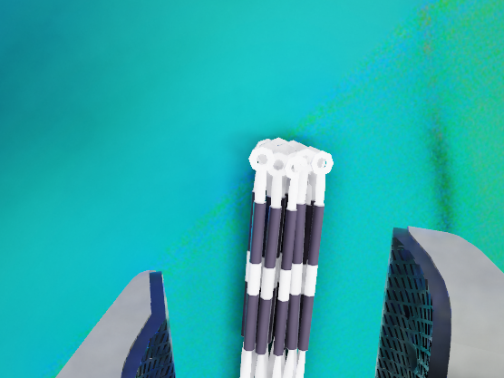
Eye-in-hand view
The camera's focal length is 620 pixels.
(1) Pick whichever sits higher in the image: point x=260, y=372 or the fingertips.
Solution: The fingertips
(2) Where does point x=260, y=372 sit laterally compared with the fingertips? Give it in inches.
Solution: Left: 0.2 in
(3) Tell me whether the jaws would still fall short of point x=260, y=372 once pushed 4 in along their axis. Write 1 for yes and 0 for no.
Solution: 0
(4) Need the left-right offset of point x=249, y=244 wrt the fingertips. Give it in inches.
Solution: Left: 0.3 in
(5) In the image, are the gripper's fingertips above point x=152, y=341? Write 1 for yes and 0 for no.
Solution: 1
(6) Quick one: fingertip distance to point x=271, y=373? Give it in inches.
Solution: About 5.0 in
